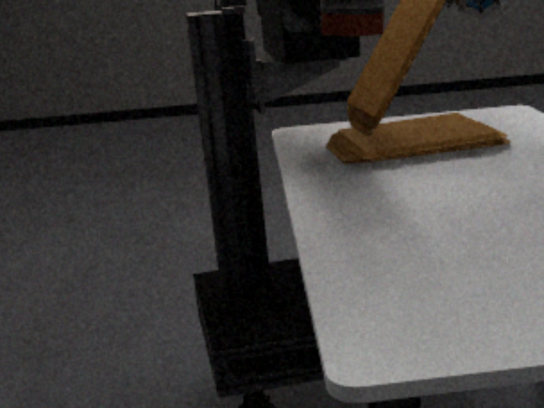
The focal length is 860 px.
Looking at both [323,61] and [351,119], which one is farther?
[351,119]

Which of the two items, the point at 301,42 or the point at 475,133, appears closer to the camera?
the point at 301,42

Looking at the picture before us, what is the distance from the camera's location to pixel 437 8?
6.659 ft

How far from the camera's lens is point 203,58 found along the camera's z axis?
2085mm

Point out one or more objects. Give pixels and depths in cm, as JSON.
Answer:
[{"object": "tray", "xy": [412, 29], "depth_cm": 210.3}]

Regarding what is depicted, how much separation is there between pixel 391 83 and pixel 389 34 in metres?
0.237

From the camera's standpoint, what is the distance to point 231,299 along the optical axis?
2266mm

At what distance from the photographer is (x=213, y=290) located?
2.351m

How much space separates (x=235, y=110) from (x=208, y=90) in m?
0.080

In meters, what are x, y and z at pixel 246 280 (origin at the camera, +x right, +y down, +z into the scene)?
(-0.068, 0.199, 2.258)

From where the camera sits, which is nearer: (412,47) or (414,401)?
(412,47)

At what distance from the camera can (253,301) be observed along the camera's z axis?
2.253 metres

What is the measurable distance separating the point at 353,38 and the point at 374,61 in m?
0.273

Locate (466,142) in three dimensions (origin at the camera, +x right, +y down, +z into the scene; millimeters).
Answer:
(483, -154, 2130)

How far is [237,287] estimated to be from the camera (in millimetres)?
2246

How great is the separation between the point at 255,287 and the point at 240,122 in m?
0.430

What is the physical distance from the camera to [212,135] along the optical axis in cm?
213.9

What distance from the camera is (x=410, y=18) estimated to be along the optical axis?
215.2cm
